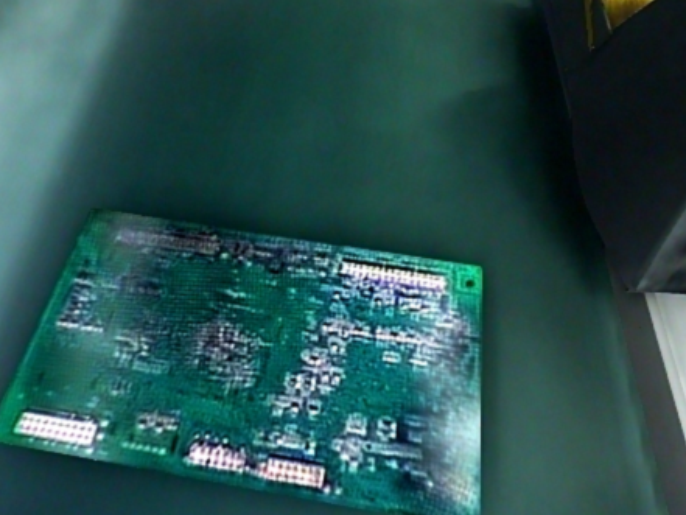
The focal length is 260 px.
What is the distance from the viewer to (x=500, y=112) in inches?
5.97

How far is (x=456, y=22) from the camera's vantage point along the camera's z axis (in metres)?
0.173

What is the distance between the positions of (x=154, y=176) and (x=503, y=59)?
0.212m

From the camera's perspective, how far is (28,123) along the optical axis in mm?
143

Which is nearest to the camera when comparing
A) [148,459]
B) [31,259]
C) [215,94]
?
[148,459]

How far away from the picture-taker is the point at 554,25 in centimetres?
16.7

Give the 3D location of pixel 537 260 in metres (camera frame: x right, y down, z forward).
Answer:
(0.093, 0.002, 0.125)

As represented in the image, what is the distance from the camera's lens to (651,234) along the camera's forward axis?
9.8cm

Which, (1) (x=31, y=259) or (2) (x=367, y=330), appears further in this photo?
(1) (x=31, y=259)

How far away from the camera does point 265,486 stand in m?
0.081

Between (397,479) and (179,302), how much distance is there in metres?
0.098

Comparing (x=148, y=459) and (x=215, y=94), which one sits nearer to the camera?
(x=148, y=459)

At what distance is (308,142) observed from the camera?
143 mm

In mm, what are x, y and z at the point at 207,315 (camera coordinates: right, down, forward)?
(-51, 22, 97)

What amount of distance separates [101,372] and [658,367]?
0.210 metres

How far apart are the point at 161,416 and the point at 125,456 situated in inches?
0.60

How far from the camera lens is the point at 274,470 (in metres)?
0.083

